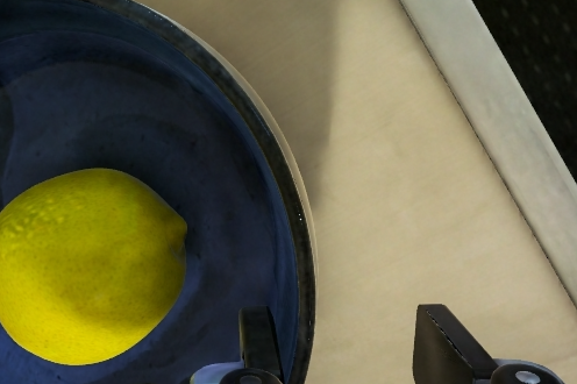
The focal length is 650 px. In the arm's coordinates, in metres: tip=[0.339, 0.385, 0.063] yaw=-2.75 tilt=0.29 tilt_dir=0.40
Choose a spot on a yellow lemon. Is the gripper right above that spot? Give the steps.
Yellow lemon: pixel (92, 270)
Going straight down, the gripper lands at: (363, 250)
Offset right in the picture ≈ -0.075 m
Offset up in the picture ≈ 0.008 m (as if seen from straight overhead; perspective puts the point's pixel below the landing spot)
Picture right, in the arm's axes = (cos(yaw), sin(yaw)) = (cos(-2.75), sin(-2.75)) = (-0.924, -0.382)
Picture up, in the arm's axes = (-sin(yaw), cos(yaw)) = (0.382, -0.924)
Move = offset right · picture right + offset up · picture up = -0.075 · (-0.924, -0.382) + 0.008 · (0.382, -0.924) = (0.072, 0.021) m
New position = tip + move = (0.339, 0.385) + (0.072, 0.021) = (0.411, 0.406) m
Distance to move = √(0.072² + 0.021²) = 0.075 m
Lined up (within 0.02 m)? 0.075 ≥ 0.02, so no
